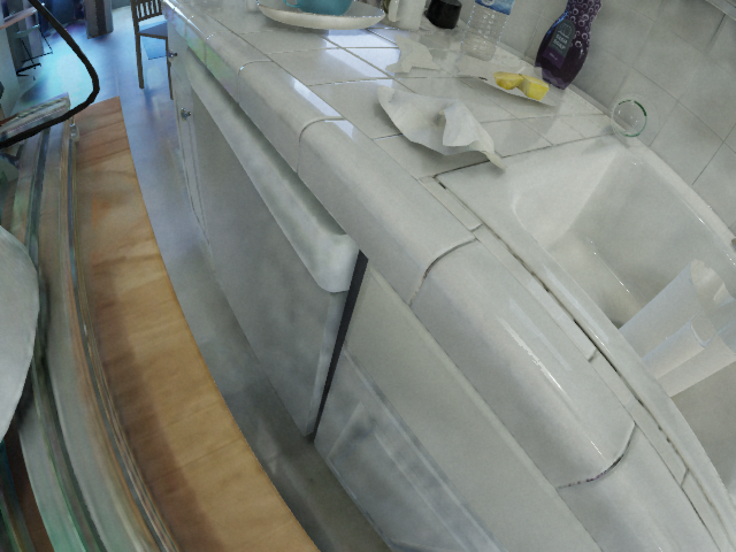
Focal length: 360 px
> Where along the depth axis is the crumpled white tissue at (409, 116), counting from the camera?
Close to 11.1 inches.
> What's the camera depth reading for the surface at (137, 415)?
About 5.1 inches from the camera.
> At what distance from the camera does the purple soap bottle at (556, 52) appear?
I'd say 20.3 inches.
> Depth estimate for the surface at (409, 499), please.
About 16.3 inches from the camera.
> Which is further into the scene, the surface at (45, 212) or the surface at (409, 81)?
The surface at (409, 81), it's more distant.
